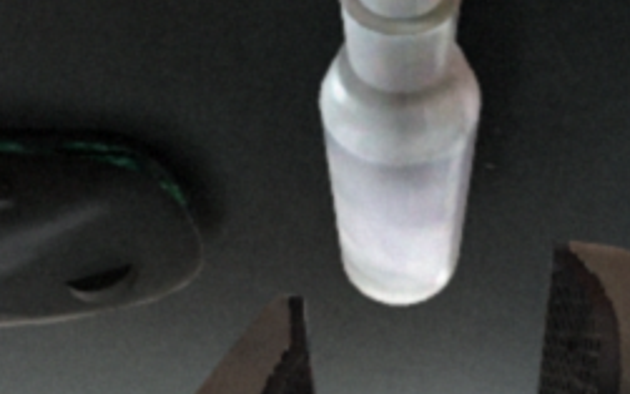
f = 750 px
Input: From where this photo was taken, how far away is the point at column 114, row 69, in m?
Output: 0.166 metres
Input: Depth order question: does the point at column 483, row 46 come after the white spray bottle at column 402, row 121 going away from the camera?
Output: yes
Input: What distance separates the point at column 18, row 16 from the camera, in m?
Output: 0.156 metres
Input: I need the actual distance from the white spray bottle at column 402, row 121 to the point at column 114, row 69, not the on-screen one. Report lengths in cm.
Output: 7.0 centimetres
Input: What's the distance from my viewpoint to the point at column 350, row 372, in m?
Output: 0.326 metres
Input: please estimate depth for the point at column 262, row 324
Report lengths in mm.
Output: 117 millimetres
